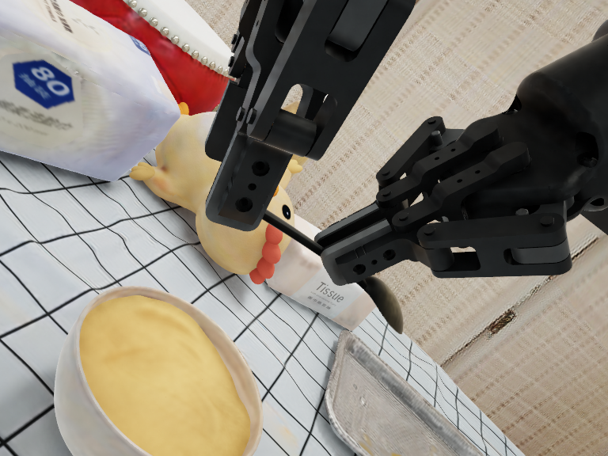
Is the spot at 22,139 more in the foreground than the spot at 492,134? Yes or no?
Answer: No
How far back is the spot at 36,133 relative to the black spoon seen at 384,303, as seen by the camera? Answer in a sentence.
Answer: The spot at 36,133 is farther from the camera than the black spoon seen at 384,303 by 4.6 inches.
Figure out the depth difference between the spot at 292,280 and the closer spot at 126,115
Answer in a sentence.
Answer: The range offset of the spot at 292,280 beyond the spot at 126,115 is 5.4 inches.
